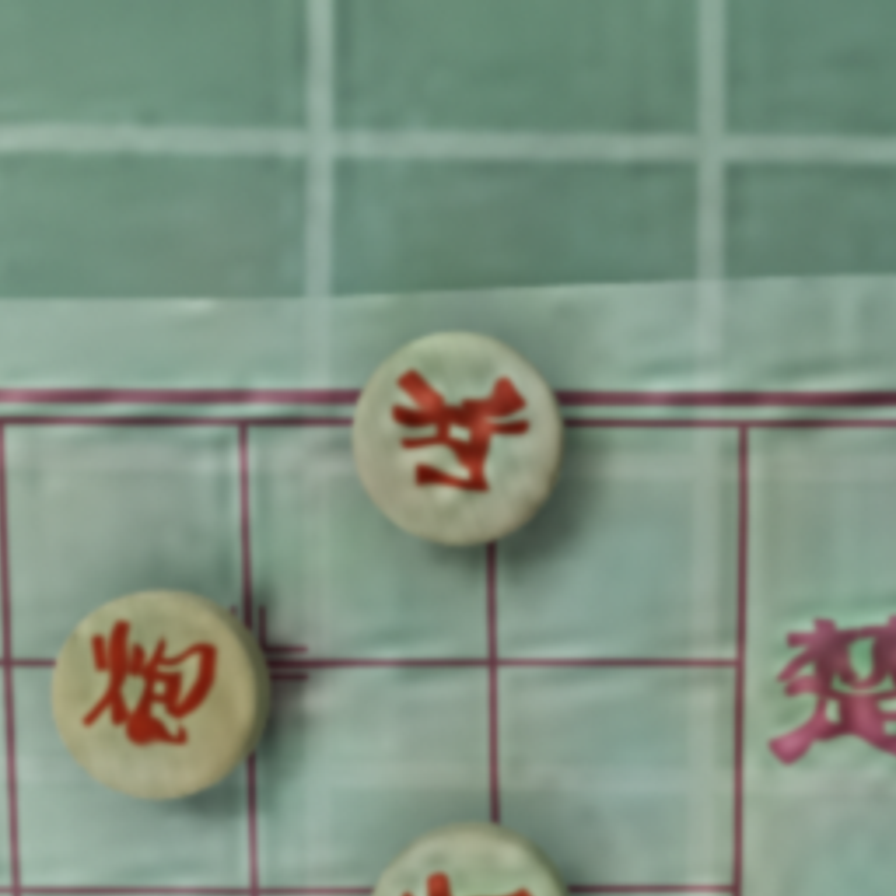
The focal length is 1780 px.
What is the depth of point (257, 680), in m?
0.213
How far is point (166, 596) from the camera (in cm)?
21.2
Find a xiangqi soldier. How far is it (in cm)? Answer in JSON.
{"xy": [467, 894], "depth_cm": 21.4}
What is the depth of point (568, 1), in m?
0.217
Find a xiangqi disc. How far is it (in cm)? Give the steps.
Position in the image: (439, 435)
Edges: (458, 333), (458, 545)
Apparent size = 545 - 333 = 212 px
Actual size ≈ 2.5 cm
Depth = focal length * actual size / apparent size = 1780 * 2.5 / 212 = 21.0 cm
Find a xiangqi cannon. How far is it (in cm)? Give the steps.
Position in the image: (159, 726)
Edges: (52, 694), (268, 694)
Apparent size = 268 - 52 = 216 px
Actual size ≈ 2.5 cm
Depth = focal length * actual size / apparent size = 1780 * 2.5 / 216 = 20.6 cm
